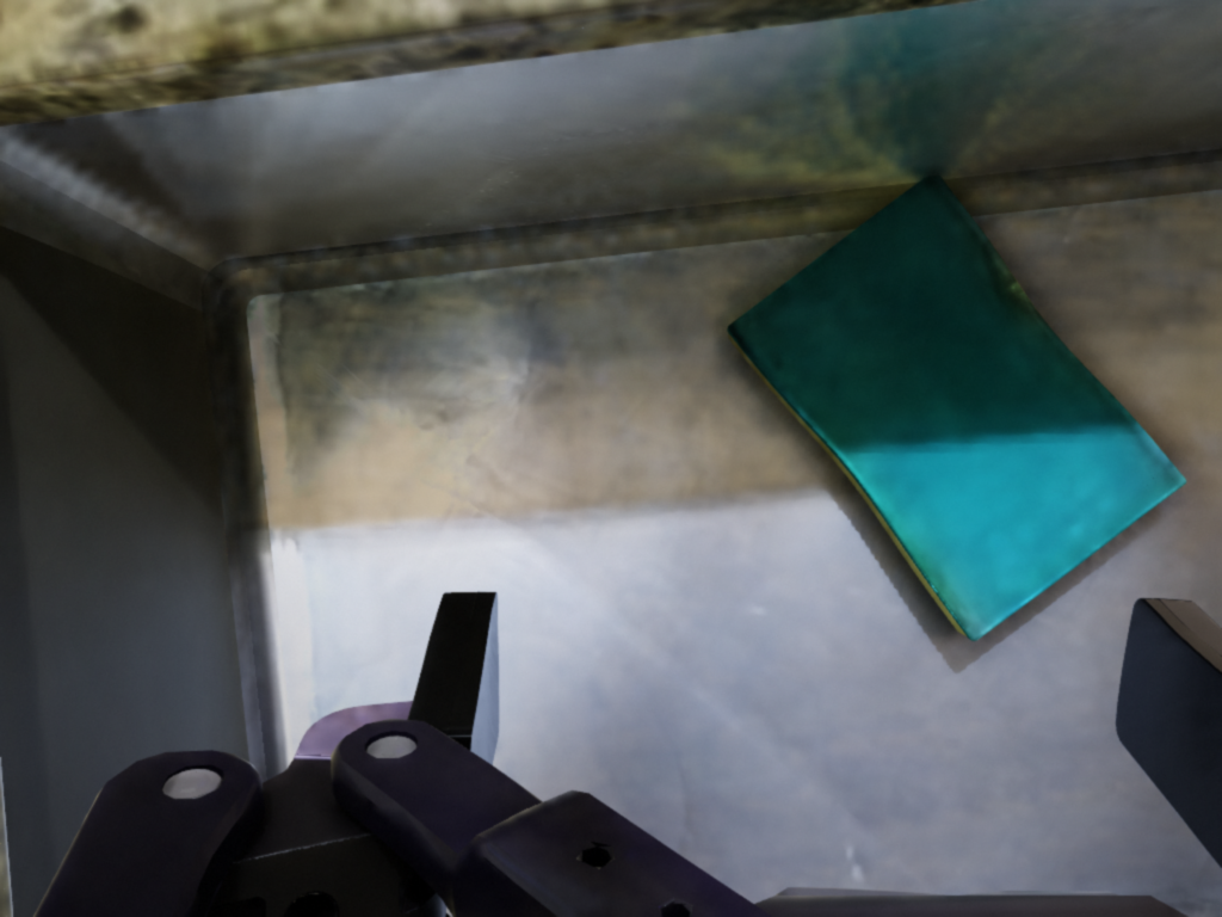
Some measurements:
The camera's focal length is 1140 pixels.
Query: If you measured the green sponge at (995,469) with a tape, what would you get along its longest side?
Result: close to 11.4cm
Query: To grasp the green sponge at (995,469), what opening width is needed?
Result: Roughly 7.2cm.
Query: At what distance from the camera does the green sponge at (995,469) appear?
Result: Approximately 32.3cm.
